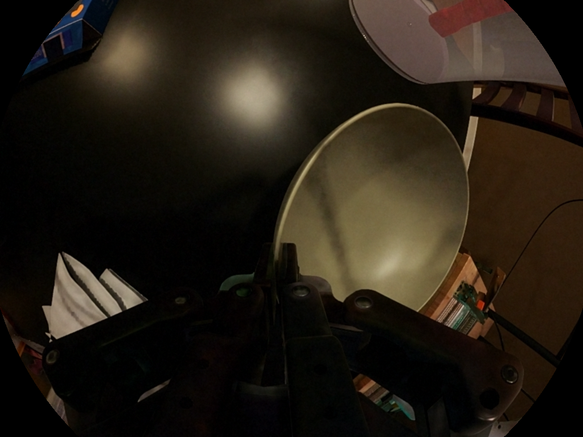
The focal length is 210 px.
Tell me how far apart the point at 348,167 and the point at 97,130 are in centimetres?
20.7

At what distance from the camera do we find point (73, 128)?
100 mm

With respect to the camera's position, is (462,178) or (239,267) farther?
(239,267)

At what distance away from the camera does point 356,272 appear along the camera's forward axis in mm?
171

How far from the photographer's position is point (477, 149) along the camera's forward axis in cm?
108.6

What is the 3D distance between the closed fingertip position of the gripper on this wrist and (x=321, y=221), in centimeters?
5.4

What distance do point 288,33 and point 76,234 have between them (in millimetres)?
267

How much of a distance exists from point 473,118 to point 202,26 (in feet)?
6.396

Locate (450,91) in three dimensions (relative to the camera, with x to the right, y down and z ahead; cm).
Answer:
(21.5, -17.2, 18.9)

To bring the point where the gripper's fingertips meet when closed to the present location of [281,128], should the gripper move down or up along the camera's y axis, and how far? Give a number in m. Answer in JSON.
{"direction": "up", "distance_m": 0.091}

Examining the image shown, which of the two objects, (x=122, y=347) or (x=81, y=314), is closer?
(x=122, y=347)

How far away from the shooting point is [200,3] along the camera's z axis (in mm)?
100

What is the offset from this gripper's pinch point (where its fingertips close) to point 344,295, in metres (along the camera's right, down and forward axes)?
(0.049, 0.043, 0.055)

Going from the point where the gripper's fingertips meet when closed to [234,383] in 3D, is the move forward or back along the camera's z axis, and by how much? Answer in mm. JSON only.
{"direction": "back", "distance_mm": 77}

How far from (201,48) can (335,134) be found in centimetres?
14.0

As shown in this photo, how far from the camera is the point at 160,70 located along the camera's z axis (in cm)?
11.4

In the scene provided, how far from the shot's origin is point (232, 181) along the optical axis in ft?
0.515

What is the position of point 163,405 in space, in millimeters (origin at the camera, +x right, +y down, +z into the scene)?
(-21, 31, 20)

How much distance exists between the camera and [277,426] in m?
0.024

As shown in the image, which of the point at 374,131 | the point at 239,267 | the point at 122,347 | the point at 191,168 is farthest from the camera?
the point at 239,267

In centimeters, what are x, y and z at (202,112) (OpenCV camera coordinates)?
(-6.7, -8.0, 13.6)

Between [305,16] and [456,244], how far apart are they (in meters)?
0.245

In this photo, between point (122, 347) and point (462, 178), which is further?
point (462, 178)

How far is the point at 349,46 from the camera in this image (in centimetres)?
14.6

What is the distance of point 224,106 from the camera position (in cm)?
13.9

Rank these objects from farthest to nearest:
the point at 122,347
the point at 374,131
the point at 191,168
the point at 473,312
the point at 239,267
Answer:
the point at 473,312 > the point at 239,267 > the point at 191,168 > the point at 374,131 > the point at 122,347

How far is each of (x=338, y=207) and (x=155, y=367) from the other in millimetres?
144
